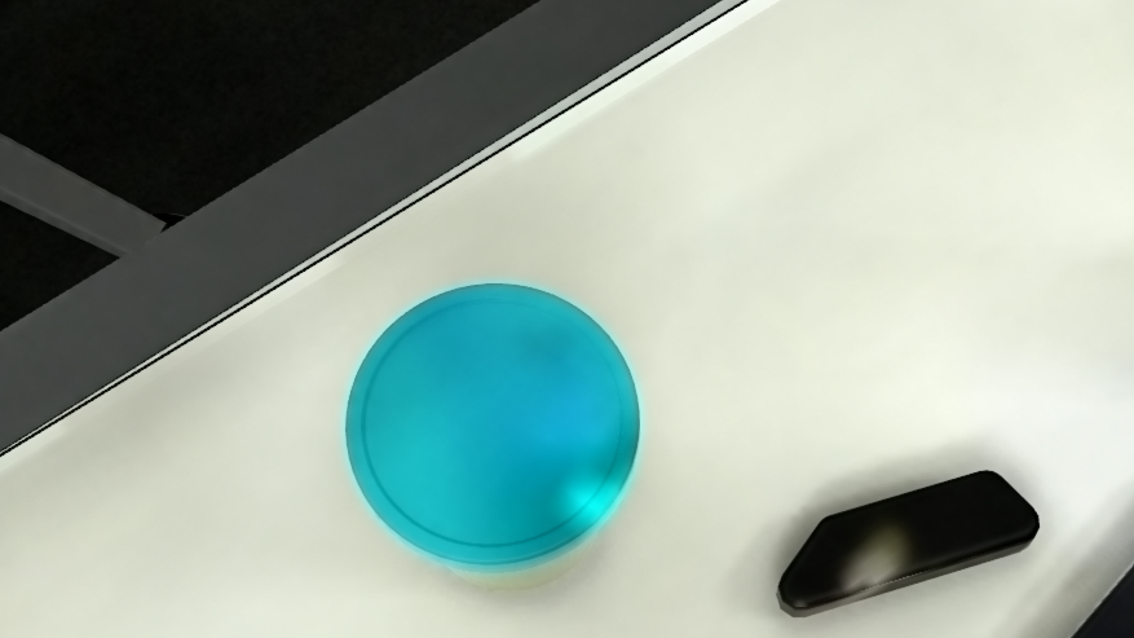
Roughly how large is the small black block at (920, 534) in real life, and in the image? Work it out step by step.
Actual span ~ 7.0 cm
Edge pixels: (781, 577), (1029, 502)
Span in the image = sqrt((1029 - 781)**2 + (577 - 502)**2) = 259 px
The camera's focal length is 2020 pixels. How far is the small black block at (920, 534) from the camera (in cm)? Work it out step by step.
Distance = focal length * actual span / span in the image = 2020 * 7.0 / 259 = 54.6 cm
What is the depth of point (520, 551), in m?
0.481
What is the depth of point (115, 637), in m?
0.553
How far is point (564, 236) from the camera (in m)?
0.596
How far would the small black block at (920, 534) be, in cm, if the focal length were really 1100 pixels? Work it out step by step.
Distance = focal length * actual span / span in the image = 1100 * 7.0 / 259 = 29.7 cm
